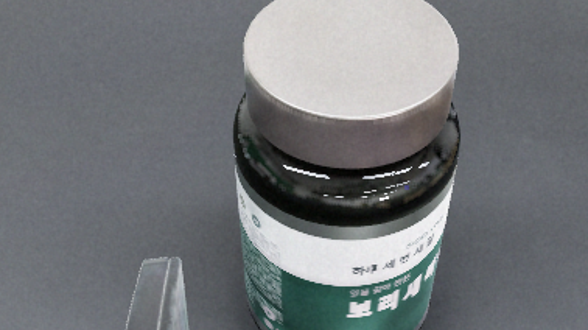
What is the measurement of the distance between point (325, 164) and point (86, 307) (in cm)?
13.1

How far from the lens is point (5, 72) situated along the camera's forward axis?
38.2cm

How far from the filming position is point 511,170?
0.340 m

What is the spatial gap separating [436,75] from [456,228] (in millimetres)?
127

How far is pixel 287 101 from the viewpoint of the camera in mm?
200

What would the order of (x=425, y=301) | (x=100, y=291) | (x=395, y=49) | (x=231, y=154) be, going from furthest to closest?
1. (x=231, y=154)
2. (x=100, y=291)
3. (x=425, y=301)
4. (x=395, y=49)

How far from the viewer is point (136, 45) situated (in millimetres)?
394

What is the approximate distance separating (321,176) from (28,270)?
0.479 feet

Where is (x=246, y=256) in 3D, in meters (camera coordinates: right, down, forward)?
(-0.015, 0.029, 0.263)

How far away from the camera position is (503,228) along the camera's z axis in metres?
0.321

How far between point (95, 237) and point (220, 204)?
0.050 m

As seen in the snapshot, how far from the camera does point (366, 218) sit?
0.713 ft

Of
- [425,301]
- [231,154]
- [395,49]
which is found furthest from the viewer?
[231,154]

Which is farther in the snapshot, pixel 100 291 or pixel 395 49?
pixel 100 291

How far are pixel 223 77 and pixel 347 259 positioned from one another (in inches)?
6.66

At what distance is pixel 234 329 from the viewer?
29.2cm

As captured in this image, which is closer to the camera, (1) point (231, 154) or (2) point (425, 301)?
(2) point (425, 301)

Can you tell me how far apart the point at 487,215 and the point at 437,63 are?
0.130m

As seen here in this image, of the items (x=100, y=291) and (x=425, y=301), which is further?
(x=100, y=291)

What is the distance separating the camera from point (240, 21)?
406mm

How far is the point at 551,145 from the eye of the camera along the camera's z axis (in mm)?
349

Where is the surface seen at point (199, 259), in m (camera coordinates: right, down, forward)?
(-0.035, 0.035, 0.311)

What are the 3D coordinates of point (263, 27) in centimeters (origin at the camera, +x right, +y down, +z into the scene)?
(-0.8, -3.6, 21.9)
